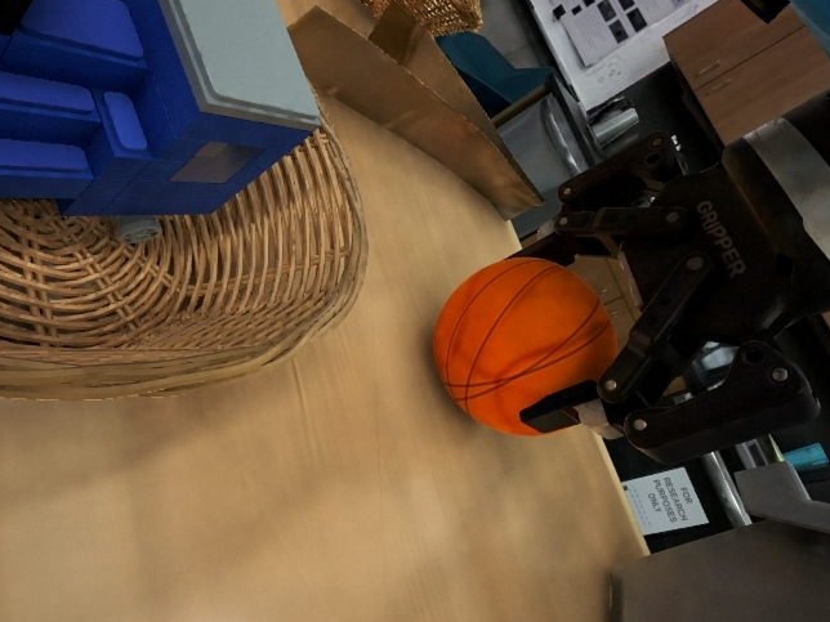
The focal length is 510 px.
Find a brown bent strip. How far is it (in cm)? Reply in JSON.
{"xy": [370, 75], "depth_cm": 28.4}
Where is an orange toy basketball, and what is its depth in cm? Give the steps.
Position in the image: (491, 334)
Edge pixels: (474, 418), (569, 269)
Span in pixels = sqrt((569 - 474)^2 + (418 - 269)^2) = 177 px
True span: about 8.3 cm
Depth = focal length * true span / span in pixels = 510 * 8.3 / 177 = 23.9 cm
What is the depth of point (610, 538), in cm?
33.8
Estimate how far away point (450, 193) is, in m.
0.379
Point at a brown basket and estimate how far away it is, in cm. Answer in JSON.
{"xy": [201, 339], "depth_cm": 12.1}
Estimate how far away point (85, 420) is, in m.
0.124
